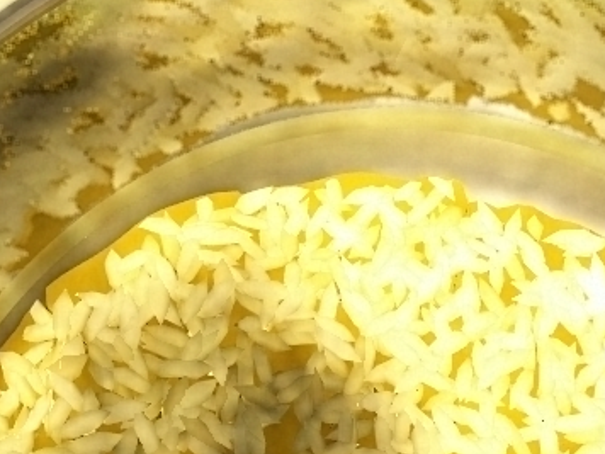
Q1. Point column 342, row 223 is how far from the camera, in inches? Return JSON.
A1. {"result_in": 6.8}

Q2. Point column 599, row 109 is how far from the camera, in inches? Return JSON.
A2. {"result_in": 6.1}

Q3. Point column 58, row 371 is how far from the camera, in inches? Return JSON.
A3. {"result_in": 6.2}

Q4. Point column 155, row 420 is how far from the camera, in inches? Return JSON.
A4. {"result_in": 6.3}

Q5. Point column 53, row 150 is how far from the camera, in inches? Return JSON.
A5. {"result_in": 4.9}

